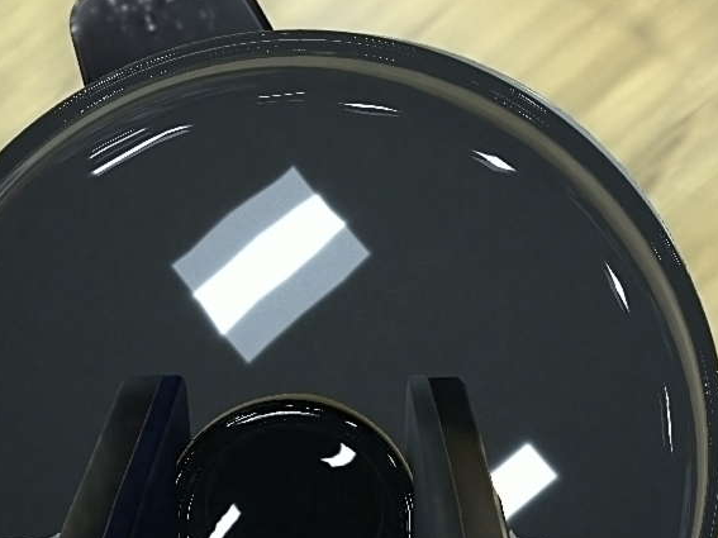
The camera sees the surface at column 424, row 15 at a depth of 0.195 meters.
The surface at column 680, row 57 appears at a camera distance of 0.197 meters.
From where the picture was taken, the surface at column 57, row 56 is about 0.194 meters away.
The distance from the camera to the surface at column 656, row 81 is 0.197 meters.
From where the picture was taken, the surface at column 621, row 38 is about 0.196 meters away.
